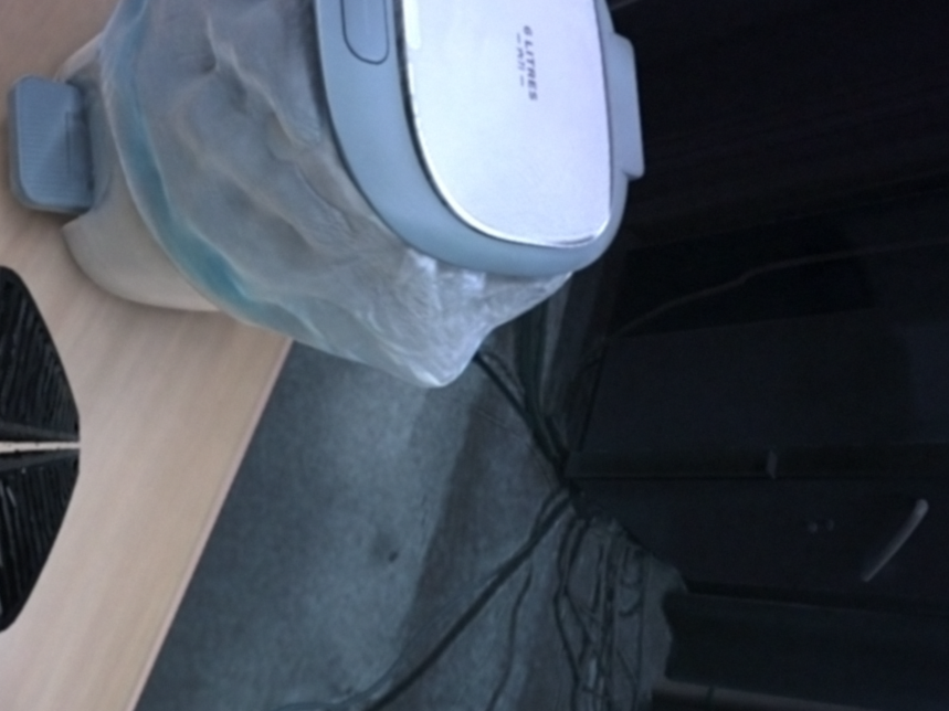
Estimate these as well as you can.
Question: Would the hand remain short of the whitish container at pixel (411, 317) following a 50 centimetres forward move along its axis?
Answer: No.

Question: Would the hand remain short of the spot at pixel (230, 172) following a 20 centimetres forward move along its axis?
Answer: No.

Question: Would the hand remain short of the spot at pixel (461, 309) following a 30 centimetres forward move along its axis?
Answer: No.

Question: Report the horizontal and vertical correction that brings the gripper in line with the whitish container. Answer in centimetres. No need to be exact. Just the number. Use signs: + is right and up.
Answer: +6, +6

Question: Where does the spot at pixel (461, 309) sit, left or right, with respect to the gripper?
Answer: right

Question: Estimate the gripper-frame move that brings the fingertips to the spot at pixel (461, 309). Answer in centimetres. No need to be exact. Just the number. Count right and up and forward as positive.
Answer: +8, +6, +23

